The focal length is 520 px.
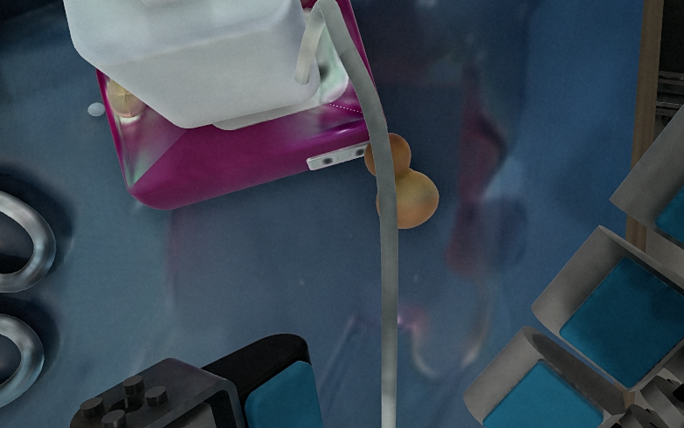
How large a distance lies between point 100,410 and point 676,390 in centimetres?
12.0

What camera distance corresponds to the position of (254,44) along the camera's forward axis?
0.137 metres

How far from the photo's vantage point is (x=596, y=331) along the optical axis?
105mm

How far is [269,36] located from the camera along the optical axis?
134 mm

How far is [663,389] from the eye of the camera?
4.28 inches

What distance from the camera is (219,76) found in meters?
0.151

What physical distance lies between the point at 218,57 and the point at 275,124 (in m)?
0.047

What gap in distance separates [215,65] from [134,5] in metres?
0.022

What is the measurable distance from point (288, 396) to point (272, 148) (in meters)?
0.096

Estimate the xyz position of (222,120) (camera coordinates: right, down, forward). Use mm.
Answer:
(-41, -31, 185)

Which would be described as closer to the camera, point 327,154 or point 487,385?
point 487,385

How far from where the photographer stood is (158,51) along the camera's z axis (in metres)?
0.131

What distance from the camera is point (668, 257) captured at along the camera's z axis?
927 millimetres

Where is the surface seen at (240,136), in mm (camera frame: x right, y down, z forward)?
(-34, -26, 184)

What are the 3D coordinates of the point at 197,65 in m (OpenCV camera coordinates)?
(-0.037, -0.038, 0.142)

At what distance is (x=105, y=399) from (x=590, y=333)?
9.9cm

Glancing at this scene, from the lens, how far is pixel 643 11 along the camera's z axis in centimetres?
22.0

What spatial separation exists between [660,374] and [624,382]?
3.230 feet

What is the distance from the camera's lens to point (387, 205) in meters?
0.093
